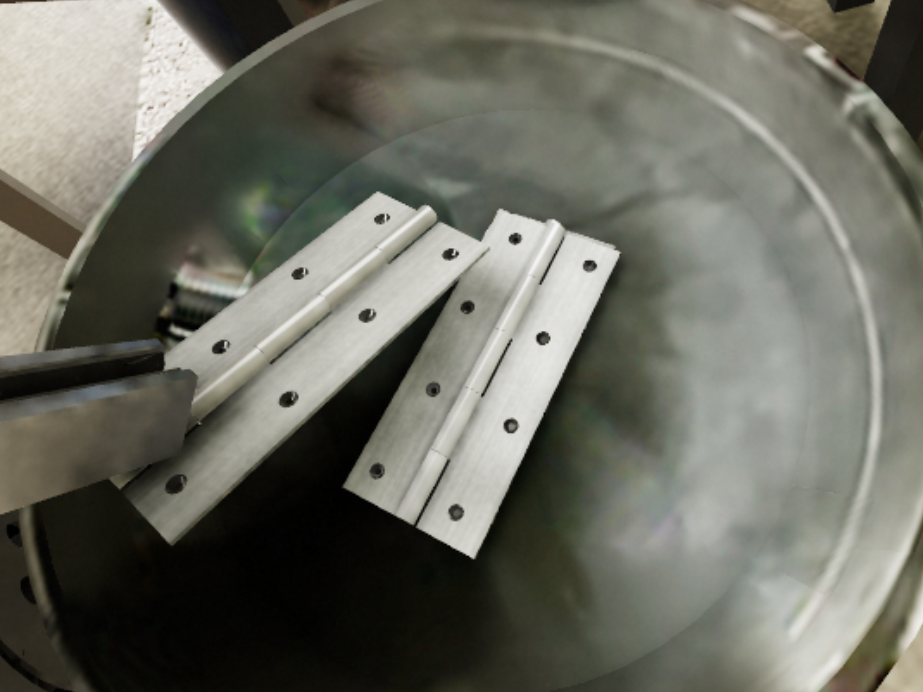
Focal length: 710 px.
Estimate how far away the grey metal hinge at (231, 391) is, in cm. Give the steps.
Physical size ≈ 12.8 cm
Edge pixels: (122, 493), (430, 207)
Size in the image = √((430 − 122)² + (493 − 207)²) = 420 px
Depth = focal length × physical size / size in the image = 710 × 12.8 / 420 = 21.6 cm
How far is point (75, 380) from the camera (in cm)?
17.7
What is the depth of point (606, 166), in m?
0.32
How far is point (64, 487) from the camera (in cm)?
16.9
